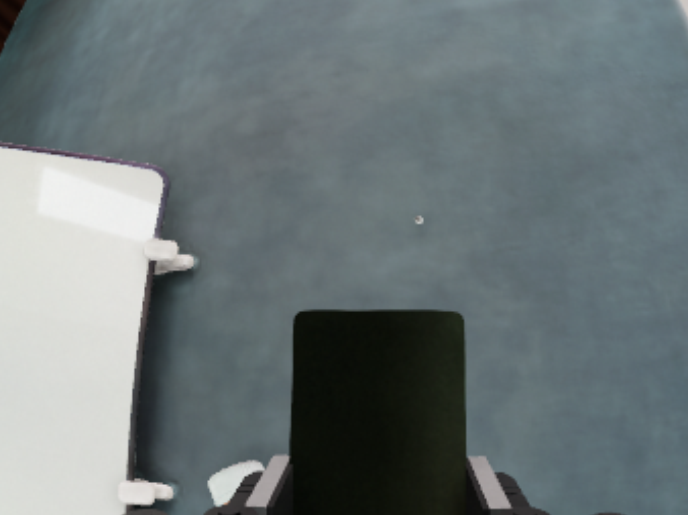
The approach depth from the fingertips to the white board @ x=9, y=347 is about 0.115 m.
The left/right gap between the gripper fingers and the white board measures 0.215 m left.
